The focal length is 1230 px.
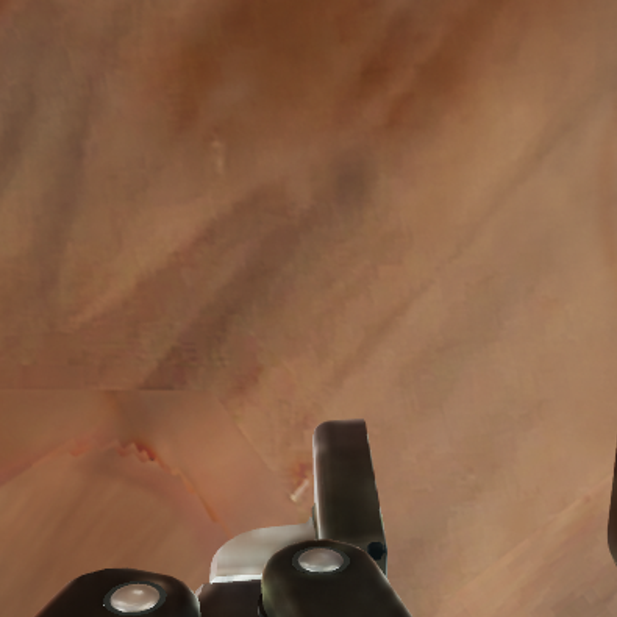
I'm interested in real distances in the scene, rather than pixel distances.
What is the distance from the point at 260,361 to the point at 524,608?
0.347 ft

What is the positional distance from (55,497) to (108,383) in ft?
0.116

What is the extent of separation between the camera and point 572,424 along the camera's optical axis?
1.048 feet

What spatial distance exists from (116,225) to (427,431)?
9.5 centimetres

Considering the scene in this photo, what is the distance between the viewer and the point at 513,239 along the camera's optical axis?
0.301 metres

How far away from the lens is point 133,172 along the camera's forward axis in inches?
11.43

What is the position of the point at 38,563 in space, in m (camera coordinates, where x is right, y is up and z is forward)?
(-0.071, -0.067, 0.324)

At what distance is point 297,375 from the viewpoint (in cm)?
31.0

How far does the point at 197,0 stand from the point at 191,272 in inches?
2.49

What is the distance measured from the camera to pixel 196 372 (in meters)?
0.308

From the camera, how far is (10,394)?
307 millimetres

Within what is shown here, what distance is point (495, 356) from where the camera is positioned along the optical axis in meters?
0.312

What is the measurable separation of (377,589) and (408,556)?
0.719 feet

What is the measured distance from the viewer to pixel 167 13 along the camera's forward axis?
279 millimetres

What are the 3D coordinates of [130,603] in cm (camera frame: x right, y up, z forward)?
(-1.7, -2.8, 11.4)

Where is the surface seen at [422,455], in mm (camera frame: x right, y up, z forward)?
(30, -39, 320)

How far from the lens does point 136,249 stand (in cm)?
29.7
